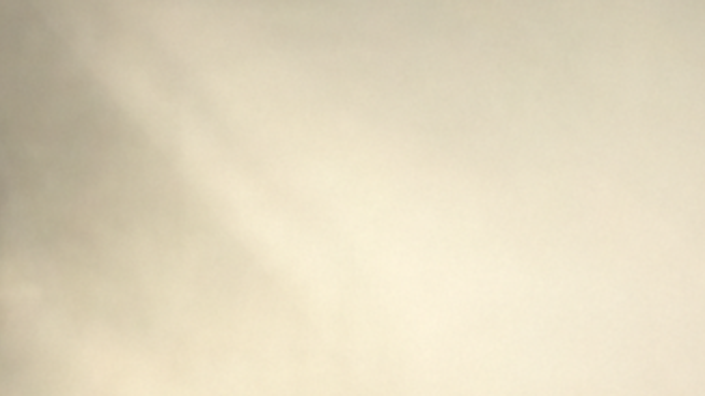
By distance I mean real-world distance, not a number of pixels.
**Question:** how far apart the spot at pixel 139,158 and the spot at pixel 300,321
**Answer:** Approx. 6.9 centimeters

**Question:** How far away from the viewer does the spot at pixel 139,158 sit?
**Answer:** Approx. 33.8 centimeters

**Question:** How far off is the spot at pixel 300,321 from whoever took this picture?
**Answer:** Approx. 31.5 centimeters

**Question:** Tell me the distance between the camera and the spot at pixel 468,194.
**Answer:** Approx. 33.7 centimeters

